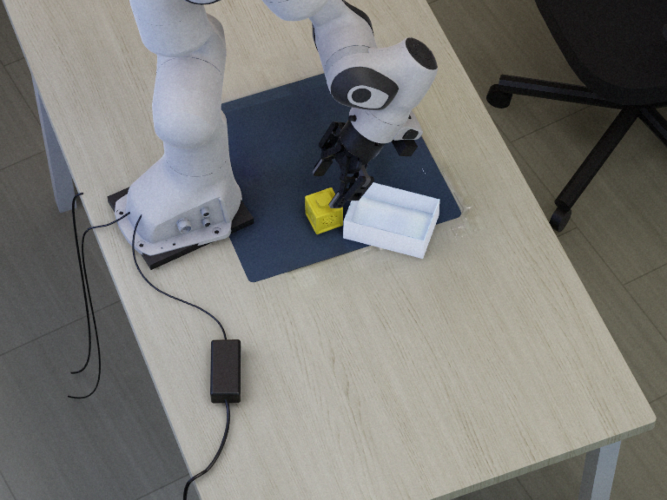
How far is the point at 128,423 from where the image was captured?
4350 mm

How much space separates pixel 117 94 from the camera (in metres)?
3.90

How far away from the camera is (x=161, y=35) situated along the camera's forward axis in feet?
10.84

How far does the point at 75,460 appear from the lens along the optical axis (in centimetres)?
430.0

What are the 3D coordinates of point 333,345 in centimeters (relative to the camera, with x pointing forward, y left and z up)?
(357.9, -0.1, -16.1)

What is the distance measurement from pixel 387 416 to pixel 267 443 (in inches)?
8.01

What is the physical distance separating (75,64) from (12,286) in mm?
769

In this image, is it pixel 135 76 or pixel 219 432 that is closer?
pixel 219 432

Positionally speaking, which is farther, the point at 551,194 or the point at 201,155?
the point at 551,194

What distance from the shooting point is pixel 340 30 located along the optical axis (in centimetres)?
346.8

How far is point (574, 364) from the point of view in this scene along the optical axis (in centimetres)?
355.4

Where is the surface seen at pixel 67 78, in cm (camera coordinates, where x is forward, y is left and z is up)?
(392.4, 49.3, 31.8)

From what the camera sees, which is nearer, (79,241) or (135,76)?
(135,76)

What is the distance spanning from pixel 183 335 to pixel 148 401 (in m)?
0.82

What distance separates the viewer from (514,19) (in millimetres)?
4983

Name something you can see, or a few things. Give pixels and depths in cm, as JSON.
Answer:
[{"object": "white box", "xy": [376, 216], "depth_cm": 373.2}, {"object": "power adapter", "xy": [230, 358], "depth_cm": 352.8}, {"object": "yellow block", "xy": [323, 220], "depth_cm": 368.8}]

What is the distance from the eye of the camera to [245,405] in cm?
351.1

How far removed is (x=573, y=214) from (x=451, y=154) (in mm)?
899
